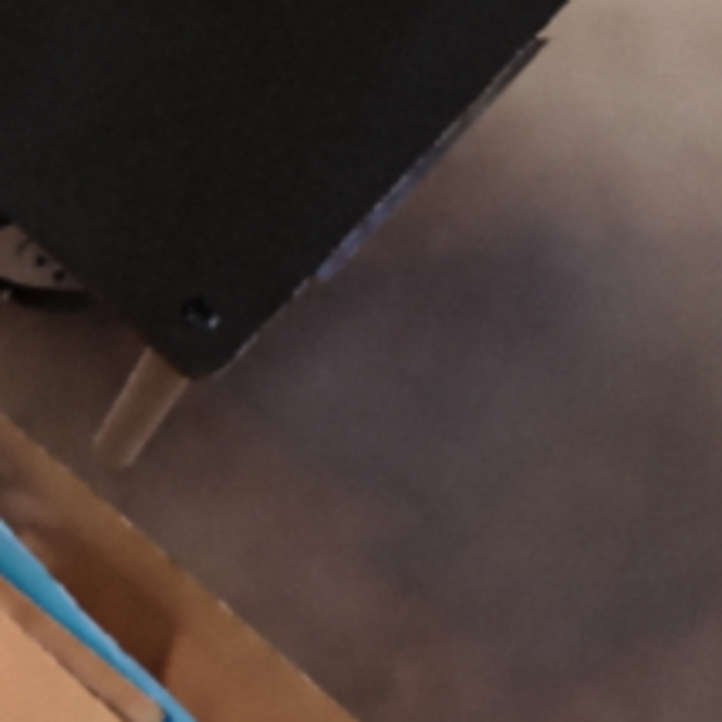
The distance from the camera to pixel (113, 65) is 21.7 inches.
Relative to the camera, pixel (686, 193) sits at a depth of 40.8 inches.
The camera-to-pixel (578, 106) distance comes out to 40.6 inches.
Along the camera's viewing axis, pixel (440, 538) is 35.7 inches out.
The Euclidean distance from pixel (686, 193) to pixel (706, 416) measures 6.0 inches.
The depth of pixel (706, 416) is 38.9 inches.
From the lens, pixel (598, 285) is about 39.1 inches away.
